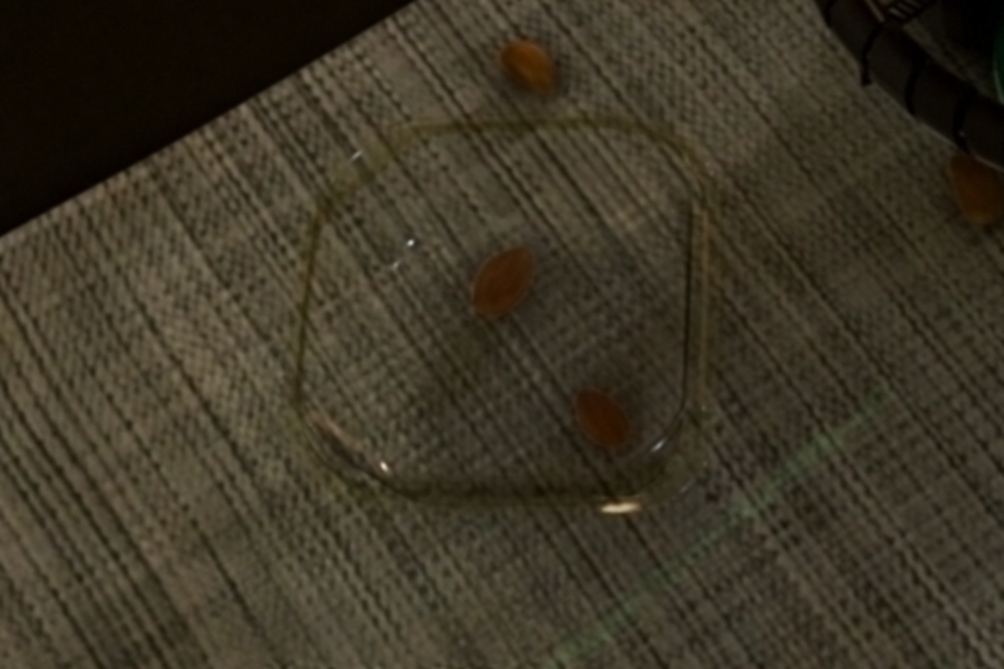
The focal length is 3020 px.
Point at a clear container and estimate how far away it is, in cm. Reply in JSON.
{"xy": [460, 433], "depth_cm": 64.2}
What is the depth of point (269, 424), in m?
0.655
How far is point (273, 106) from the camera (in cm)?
69.7
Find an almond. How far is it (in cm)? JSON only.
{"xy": [507, 271], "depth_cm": 65.2}
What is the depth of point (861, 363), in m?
0.634
